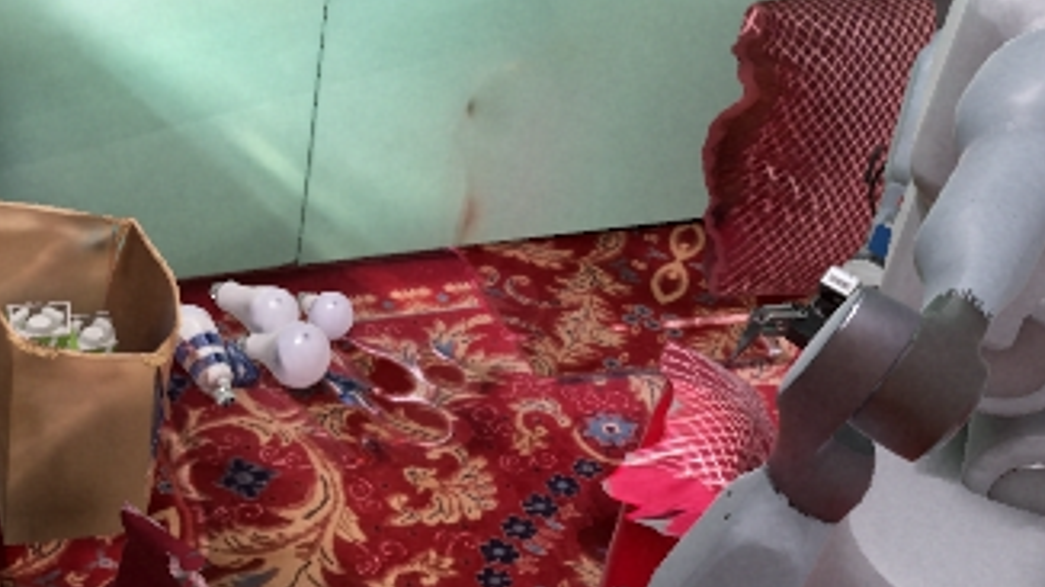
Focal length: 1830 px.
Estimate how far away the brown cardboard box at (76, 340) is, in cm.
212.1
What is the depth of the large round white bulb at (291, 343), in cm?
228.8
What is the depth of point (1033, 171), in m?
1.373
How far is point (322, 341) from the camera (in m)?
2.267
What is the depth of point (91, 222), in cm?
210.6
